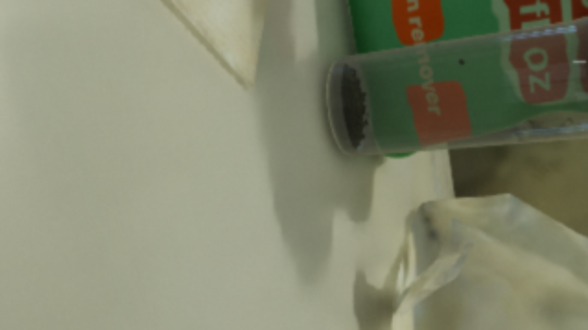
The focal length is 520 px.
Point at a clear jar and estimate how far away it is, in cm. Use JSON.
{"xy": [531, 70], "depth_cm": 17.2}
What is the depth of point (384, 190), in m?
0.269
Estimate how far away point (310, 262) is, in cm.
17.1
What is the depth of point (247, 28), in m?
0.145
